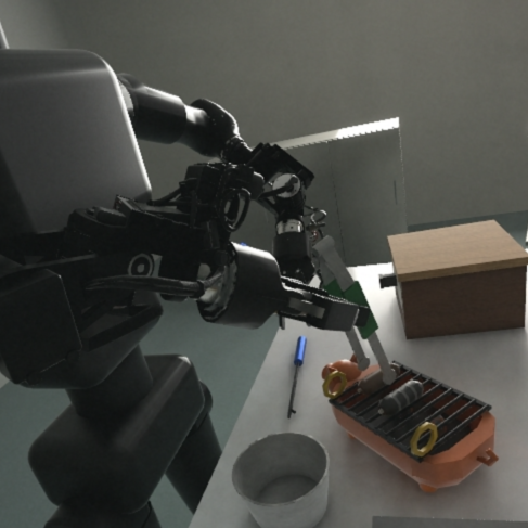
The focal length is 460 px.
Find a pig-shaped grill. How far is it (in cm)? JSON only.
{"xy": [344, 378], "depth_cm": 59.8}
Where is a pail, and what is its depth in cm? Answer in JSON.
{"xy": [290, 488], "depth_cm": 56.0}
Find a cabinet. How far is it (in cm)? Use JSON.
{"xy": [428, 288], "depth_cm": 75.9}
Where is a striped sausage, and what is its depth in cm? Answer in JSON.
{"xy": [394, 398], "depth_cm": 54.3}
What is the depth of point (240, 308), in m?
0.389
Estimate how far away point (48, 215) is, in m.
0.488
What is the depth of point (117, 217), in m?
0.324
